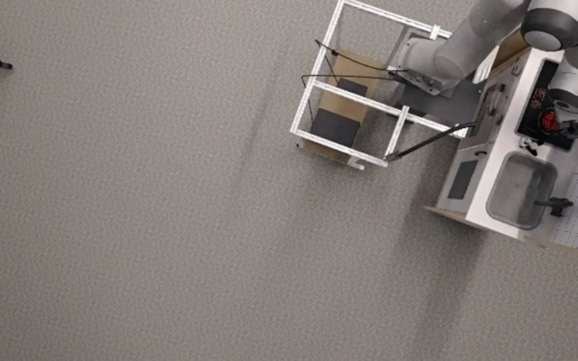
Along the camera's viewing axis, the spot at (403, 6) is 2.20m out.
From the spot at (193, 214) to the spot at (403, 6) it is 1.49m.
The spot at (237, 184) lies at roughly 2.25m from the camera.
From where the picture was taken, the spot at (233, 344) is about 2.24m away.
